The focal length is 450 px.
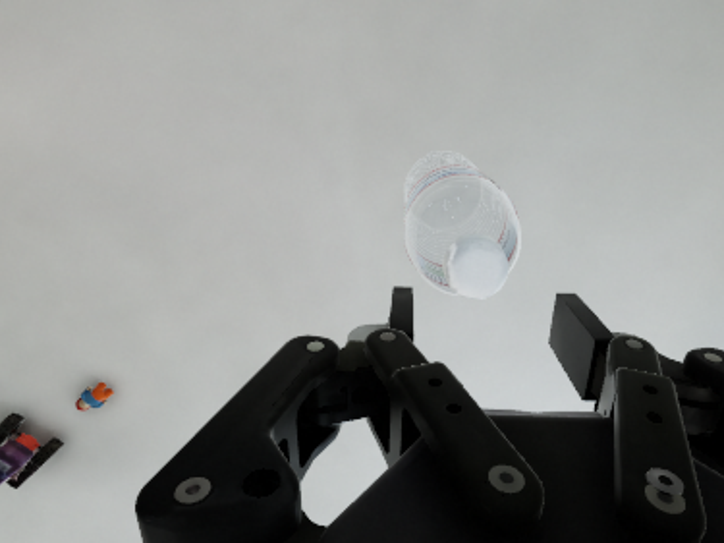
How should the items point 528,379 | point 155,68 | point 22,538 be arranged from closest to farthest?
point 155,68
point 528,379
point 22,538

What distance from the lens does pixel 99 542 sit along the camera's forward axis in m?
0.547

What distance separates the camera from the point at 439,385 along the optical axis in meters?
0.090

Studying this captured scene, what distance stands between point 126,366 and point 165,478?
43.0 centimetres

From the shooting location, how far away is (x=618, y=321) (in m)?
0.399

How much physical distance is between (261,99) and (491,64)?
17.7cm

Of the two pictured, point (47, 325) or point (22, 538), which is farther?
point (22, 538)

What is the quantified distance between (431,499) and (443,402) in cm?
1.8

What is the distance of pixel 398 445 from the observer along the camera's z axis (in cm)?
10.0

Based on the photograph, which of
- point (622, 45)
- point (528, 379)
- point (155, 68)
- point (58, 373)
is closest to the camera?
point (622, 45)

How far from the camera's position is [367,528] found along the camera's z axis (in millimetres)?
67

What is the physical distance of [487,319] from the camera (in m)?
0.410

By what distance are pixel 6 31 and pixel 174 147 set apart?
129 millimetres

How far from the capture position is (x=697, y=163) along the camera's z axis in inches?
13.56

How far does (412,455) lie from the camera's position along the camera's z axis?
0.269ft

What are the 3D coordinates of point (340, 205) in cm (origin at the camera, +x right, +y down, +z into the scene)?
(-1.4, -5.4, 38.6)

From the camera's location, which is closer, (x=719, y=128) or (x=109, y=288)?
(x=719, y=128)

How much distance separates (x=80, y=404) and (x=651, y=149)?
0.560 metres

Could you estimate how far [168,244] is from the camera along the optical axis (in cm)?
41.3

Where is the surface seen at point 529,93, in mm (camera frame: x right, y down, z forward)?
(133, -137, 341)

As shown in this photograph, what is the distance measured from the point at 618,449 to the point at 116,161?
412 mm

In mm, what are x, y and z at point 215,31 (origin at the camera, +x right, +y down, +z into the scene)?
(-101, -172, 351)

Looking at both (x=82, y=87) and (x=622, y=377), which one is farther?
(x=82, y=87)
